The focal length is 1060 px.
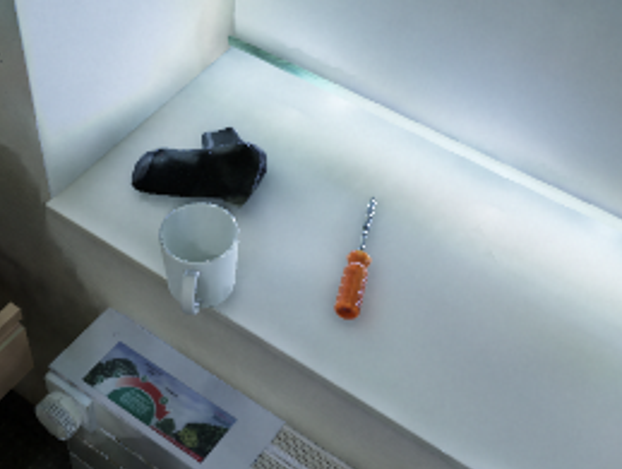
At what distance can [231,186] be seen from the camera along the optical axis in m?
1.38

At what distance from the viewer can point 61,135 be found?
4.401ft

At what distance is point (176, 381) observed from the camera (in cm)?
141.6

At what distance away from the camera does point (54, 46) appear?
1.24m

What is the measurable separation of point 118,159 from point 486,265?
51.0cm

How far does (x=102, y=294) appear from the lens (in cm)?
148.0

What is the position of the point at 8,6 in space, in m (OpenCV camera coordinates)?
(-0.341, -0.256, 1.156)

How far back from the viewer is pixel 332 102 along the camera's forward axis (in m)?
1.53

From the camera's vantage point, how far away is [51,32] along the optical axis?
1224 mm

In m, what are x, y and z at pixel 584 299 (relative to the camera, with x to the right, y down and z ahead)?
(0.330, 0.075, 1.323)

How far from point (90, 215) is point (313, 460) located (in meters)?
0.42

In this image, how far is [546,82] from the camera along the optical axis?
126.6 cm

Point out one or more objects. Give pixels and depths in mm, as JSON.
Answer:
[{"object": "orange screwdriver", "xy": [359, 272], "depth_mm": 1295}, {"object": "white mug", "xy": [190, 268], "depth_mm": 1209}]
